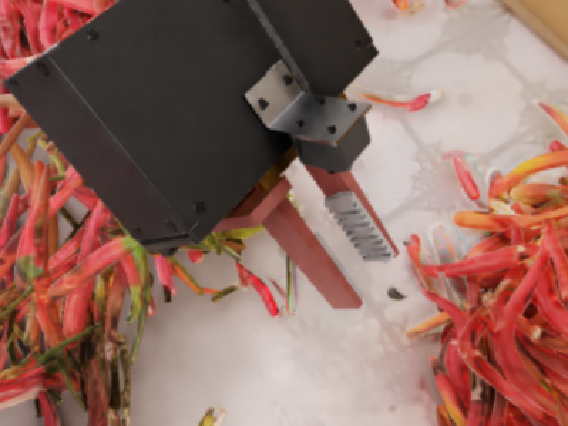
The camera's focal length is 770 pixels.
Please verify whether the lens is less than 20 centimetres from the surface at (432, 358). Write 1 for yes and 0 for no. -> 0
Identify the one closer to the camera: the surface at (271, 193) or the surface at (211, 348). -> the surface at (271, 193)
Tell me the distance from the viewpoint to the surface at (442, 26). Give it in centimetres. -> approx. 52.3 centimetres
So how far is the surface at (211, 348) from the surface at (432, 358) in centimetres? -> approx. 12.6 centimetres
